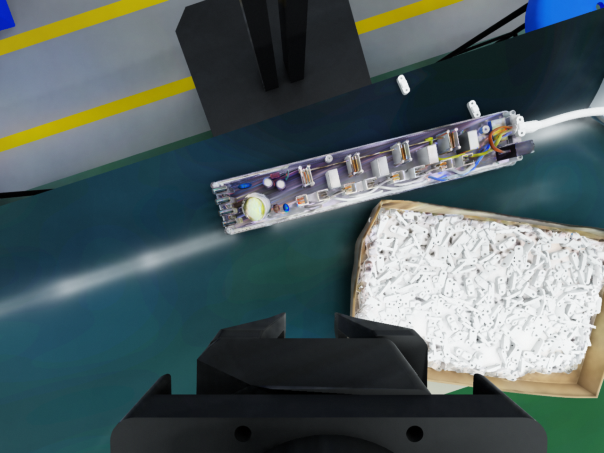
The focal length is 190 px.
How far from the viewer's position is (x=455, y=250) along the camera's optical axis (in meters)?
0.214

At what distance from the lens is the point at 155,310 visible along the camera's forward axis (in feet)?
0.764

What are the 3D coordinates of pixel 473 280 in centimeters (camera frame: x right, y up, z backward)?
(19.5, -6.1, -21.7)

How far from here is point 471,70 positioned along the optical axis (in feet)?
0.717

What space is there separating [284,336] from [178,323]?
179mm

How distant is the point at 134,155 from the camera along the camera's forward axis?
3.007 ft

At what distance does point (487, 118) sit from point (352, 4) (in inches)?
44.74

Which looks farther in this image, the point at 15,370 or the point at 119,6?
the point at 119,6

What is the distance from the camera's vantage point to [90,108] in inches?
35.18

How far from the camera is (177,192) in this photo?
0.221 metres

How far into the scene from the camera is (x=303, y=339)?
0.233ft

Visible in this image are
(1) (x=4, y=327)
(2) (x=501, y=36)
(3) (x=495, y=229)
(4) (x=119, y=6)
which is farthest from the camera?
(4) (x=119, y=6)

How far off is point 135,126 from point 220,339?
124.0 centimetres

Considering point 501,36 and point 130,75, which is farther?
point 130,75

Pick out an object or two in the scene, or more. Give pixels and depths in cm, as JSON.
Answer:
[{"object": "white cord", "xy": [531, 124], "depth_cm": 20.0}, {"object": "long narrow electronic strip", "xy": [278, 188], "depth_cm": 19.2}]

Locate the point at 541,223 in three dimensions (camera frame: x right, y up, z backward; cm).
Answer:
(25.8, 0.3, -20.6)

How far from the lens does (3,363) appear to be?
233 mm

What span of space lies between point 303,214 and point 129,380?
30.1 centimetres
